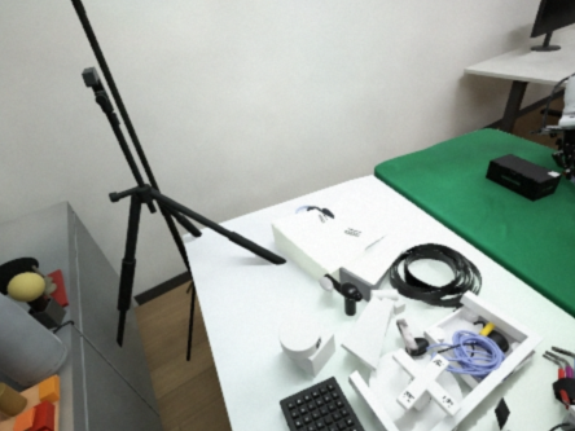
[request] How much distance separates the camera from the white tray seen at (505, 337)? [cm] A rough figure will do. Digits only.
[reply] 72
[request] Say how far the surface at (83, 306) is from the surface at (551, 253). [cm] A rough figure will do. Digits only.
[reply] 144
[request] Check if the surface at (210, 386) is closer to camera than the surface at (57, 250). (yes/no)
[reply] No
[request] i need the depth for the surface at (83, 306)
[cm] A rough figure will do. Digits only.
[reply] 102
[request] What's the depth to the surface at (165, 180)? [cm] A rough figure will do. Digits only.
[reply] 164
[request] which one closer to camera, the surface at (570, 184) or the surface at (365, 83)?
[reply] surface at (570, 184)
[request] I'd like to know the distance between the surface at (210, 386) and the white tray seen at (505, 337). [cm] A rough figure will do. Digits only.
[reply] 124
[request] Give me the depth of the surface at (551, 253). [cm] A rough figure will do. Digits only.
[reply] 90
